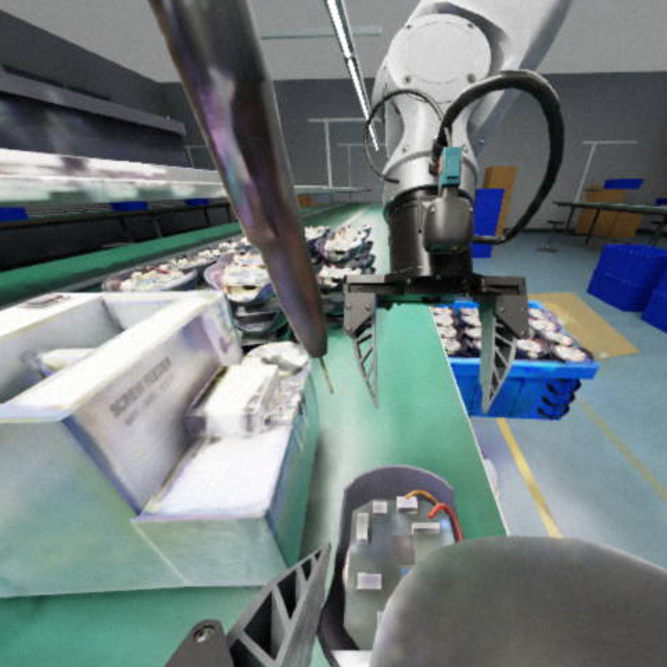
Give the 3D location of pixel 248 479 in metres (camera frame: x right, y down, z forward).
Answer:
(-0.040, 0.078, 0.147)

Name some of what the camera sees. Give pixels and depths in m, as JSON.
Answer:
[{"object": "white screw feeder", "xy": [39, 390], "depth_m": 0.125}]

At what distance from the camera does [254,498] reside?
0.451 feet

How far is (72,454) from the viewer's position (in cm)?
11.8

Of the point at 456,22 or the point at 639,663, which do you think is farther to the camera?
the point at 456,22

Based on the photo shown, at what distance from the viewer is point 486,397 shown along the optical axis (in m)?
0.182

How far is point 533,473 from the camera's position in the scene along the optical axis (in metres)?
0.930

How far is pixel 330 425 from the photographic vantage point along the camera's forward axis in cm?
28.2

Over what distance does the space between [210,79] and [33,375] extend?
19.0 centimetres

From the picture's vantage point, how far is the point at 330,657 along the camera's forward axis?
0.291 feet

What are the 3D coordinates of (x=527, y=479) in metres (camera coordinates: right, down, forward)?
(0.790, 0.585, 0.916)

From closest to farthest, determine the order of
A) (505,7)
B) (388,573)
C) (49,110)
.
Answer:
(388,573)
(505,7)
(49,110)

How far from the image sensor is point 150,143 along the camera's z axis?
52.3cm

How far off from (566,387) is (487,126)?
0.570 metres

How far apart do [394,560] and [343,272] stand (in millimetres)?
381

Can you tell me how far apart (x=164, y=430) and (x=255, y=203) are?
129 millimetres

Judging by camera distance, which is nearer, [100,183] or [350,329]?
[350,329]

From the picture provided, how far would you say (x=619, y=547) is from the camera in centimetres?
68.6
